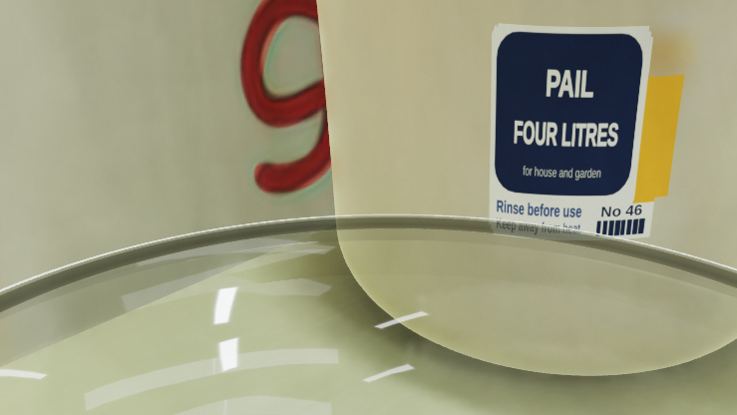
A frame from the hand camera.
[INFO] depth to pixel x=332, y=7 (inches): 15
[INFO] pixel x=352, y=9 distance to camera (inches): 15
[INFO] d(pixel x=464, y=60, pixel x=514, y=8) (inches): 1
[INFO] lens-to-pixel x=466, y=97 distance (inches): 14
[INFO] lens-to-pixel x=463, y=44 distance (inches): 14
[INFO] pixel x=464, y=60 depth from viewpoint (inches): 14
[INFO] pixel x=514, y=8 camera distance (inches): 13
